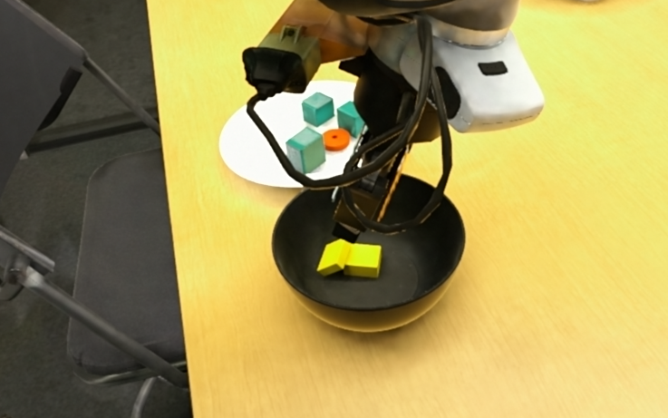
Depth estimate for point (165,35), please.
The depth is 101.9 cm.
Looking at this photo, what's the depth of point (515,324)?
Point (515,324) sits about 56.0 cm away.
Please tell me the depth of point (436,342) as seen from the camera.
55.3 cm, roughly.
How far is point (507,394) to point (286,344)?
It's about 18.9 cm.
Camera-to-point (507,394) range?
I'd say 51.2 cm.
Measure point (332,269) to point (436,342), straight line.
My estimate is 11.6 cm.
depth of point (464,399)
Depth: 51.3 cm.
